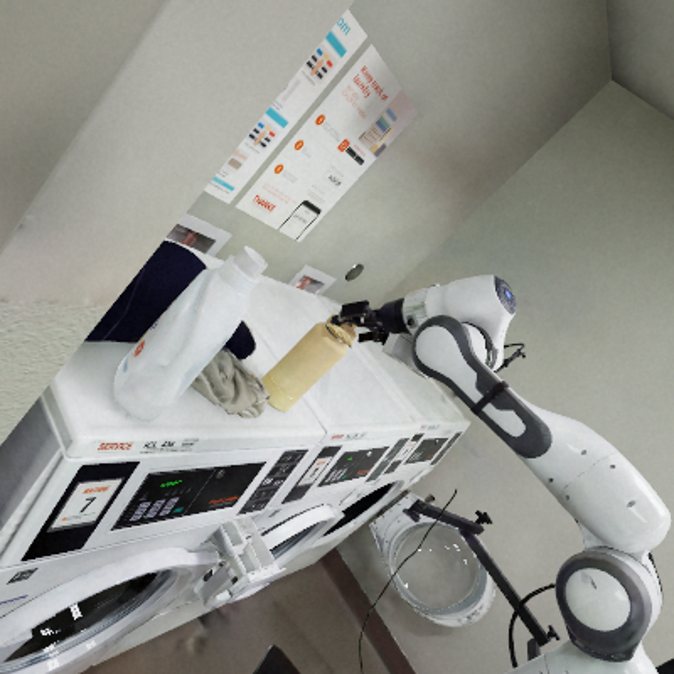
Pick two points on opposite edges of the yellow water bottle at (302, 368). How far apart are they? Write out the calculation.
Physical size: about 9.0 cm
Endpoints: (286, 352), (316, 382)
Size in the image = sqrt((316 - 286)^2 + (382 - 352)^2) = 42 px
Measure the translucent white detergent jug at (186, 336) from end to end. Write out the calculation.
Physical size: about 27.4 cm
Endpoints: (123, 409), (242, 273)
Size in the image = sqrt((242 - 123)^2 + (409 - 273)^2) = 181 px
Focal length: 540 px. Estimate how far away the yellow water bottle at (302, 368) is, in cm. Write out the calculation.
Depth = focal length * physical size / size in the image = 540 * 9.0 / 42 = 115.7 cm
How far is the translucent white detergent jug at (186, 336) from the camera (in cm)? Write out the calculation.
Depth = focal length * physical size / size in the image = 540 * 27.4 / 181 = 81.7 cm
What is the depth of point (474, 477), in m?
2.543
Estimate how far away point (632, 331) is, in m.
2.271
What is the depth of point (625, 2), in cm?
187.4
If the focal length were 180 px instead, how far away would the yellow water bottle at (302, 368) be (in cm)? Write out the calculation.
Depth = focal length * physical size / size in the image = 180 * 9.0 / 42 = 38.6 cm
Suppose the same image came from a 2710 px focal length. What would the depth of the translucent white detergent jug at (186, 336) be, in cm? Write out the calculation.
Depth = focal length * physical size / size in the image = 2710 * 27.4 / 181 = 410.2 cm
